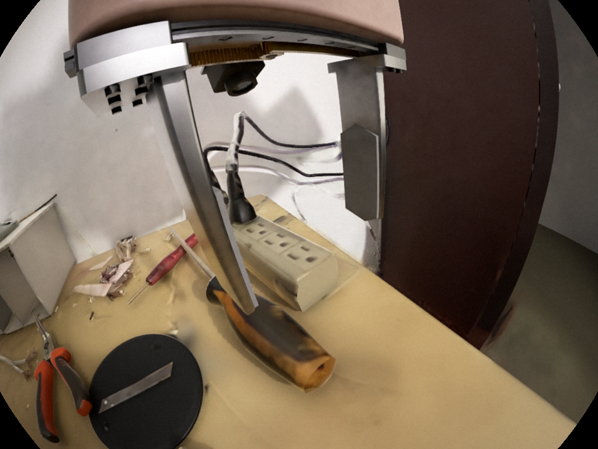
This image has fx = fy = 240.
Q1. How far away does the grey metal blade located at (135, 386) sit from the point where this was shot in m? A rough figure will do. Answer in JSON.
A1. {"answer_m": 0.11}

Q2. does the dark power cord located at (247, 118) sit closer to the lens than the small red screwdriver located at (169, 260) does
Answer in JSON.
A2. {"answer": false}

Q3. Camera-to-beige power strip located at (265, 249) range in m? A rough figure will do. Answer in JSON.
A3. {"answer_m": 0.19}

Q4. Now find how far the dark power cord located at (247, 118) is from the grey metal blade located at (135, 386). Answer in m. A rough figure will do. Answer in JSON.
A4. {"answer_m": 0.31}

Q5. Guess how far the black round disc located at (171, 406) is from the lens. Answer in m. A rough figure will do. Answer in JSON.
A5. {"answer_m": 0.10}

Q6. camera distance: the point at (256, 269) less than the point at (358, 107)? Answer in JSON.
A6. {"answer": false}

